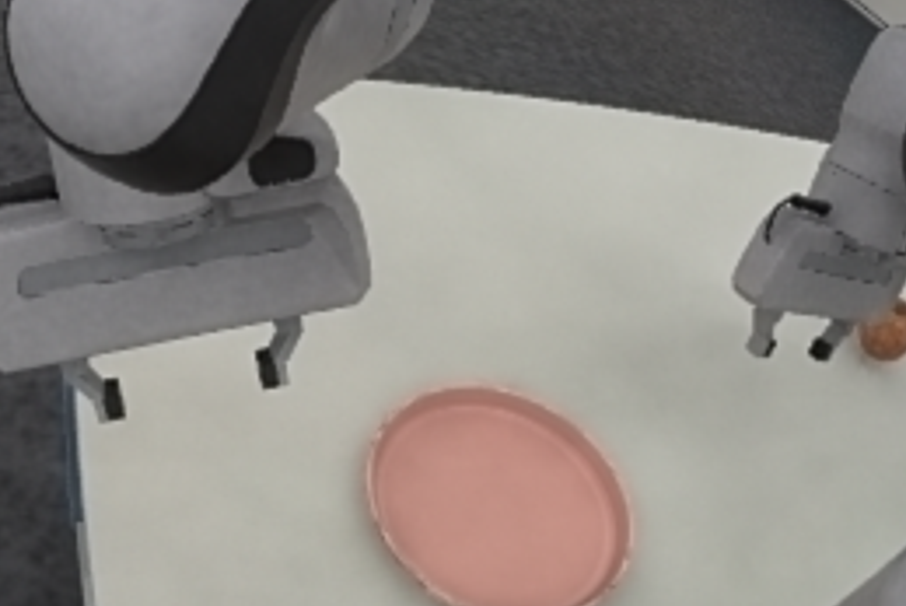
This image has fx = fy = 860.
Edge to edge, how wide is the pink plate at 463,530? Tell me briefly. Somewhere near 20.0 cm.
